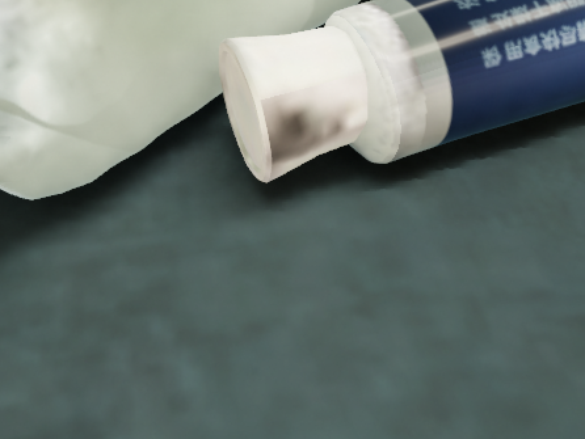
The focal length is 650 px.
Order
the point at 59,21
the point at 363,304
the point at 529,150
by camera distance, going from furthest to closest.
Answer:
1. the point at 529,150
2. the point at 363,304
3. the point at 59,21

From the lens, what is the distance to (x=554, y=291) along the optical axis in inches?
5.19

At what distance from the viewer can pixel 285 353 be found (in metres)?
0.124

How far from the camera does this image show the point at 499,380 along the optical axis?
0.395 ft

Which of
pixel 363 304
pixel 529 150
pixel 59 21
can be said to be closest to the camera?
pixel 59 21

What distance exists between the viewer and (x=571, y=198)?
0.146 meters

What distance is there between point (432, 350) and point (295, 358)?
0.025 m

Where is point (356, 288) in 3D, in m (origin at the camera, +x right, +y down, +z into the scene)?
(0.013, 0.014, 0.133)

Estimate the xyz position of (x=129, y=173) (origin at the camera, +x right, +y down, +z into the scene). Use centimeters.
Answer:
(-4.0, -1.1, 15.4)

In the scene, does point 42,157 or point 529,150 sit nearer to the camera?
point 42,157

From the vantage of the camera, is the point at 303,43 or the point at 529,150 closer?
the point at 303,43

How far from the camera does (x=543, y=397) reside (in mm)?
118

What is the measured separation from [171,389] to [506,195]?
83 millimetres

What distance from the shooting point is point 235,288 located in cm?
13.3

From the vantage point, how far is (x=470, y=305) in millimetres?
130

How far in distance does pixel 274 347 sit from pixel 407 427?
27 mm

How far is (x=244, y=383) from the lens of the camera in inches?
4.74

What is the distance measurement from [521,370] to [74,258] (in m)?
0.092

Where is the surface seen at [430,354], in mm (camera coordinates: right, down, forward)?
(25, 25, 124)

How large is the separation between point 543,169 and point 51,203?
0.374 feet

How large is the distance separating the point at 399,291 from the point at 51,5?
0.279 feet

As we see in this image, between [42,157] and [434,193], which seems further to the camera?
[434,193]

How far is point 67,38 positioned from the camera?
11.2 centimetres
